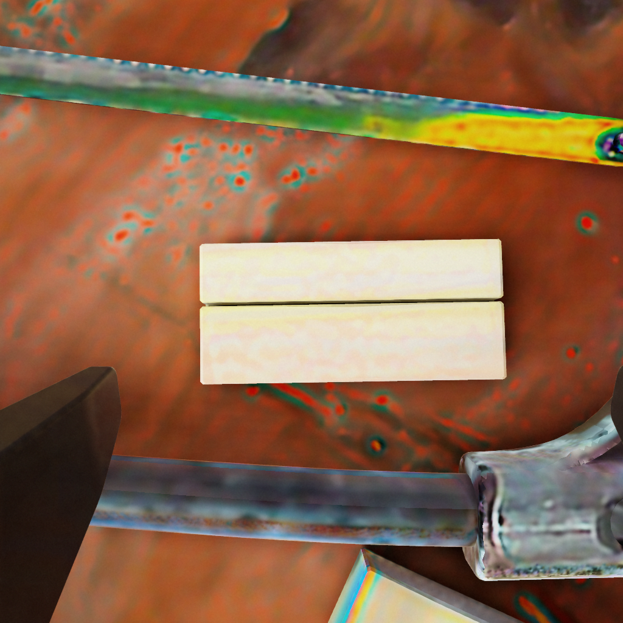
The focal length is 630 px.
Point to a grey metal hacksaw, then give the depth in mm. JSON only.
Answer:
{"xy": [518, 535], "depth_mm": 140}

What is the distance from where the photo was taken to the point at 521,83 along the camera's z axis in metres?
0.175

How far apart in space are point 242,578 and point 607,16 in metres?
0.183

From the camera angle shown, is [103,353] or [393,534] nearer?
[393,534]

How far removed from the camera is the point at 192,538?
0.166 m

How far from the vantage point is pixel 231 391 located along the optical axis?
0.169 m

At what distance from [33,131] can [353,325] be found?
0.104 metres

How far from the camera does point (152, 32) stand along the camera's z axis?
17.6 centimetres

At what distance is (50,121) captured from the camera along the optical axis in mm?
174

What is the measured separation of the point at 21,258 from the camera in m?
0.171

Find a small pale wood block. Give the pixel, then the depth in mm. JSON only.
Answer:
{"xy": [280, 308], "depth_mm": 152}

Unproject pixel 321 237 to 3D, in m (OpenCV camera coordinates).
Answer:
(0.003, -0.020, 0.172)

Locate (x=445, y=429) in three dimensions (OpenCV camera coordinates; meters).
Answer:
(0.036, 0.031, 0.168)

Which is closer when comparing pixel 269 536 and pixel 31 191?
pixel 269 536

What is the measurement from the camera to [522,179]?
0.568 feet

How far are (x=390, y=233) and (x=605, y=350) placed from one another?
0.066m

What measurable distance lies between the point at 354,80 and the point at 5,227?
0.104 m

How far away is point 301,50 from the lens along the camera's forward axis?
0.577 ft

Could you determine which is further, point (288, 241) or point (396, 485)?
point (288, 241)
